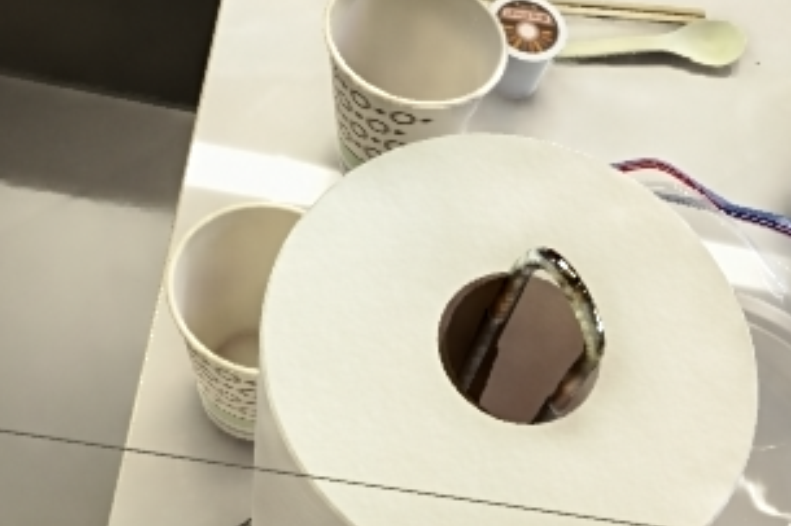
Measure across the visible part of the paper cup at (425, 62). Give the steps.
Physical span ≈ 9.3 cm
Opposite edges: (332, 73), (507, 53)
Span in pixels = √((507 - 332)² + (73 - 53)²) = 176 px
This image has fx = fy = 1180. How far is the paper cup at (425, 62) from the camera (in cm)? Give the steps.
Depth = focal length · physical span / span in pixels = 1180 · 9.3 / 176 = 62.4 cm
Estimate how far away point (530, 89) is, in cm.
74.7
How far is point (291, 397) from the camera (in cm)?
29.0
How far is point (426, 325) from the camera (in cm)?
30.6
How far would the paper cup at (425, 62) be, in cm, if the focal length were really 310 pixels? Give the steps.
Depth = focal length · physical span / span in pixels = 310 · 9.3 / 176 = 16.4 cm
